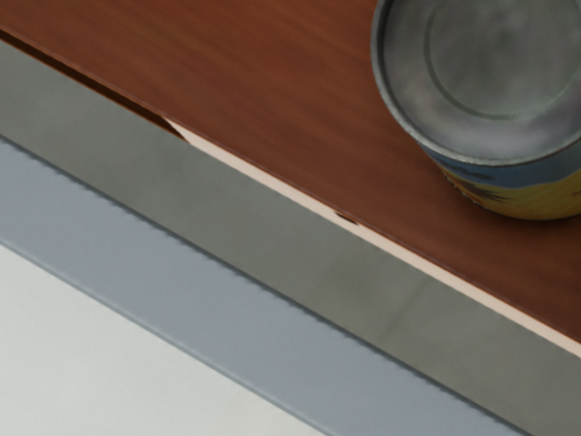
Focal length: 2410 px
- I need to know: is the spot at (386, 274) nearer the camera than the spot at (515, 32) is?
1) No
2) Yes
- 1) No
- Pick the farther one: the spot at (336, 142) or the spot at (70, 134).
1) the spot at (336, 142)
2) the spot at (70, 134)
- 2) the spot at (70, 134)
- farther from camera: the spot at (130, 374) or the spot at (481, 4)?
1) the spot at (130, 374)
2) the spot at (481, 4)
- 1) the spot at (130, 374)
